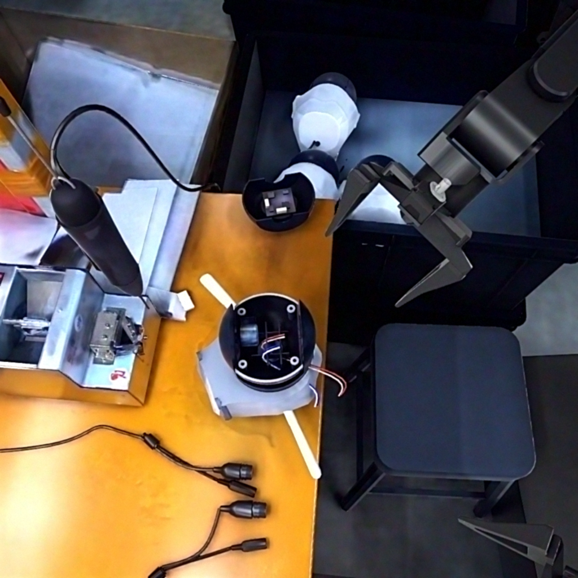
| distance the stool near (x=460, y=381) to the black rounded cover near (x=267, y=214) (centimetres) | 49.8 |
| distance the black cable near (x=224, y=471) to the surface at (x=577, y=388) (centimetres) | 90.5 |
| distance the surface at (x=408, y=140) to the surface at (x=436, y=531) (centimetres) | 91.1 |
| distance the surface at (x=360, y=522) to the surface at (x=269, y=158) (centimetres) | 88.2 |
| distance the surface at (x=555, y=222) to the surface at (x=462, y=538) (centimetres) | 77.3 |
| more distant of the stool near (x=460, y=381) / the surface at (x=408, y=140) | surface at (x=408, y=140) |
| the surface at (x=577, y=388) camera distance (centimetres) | 122.0 |
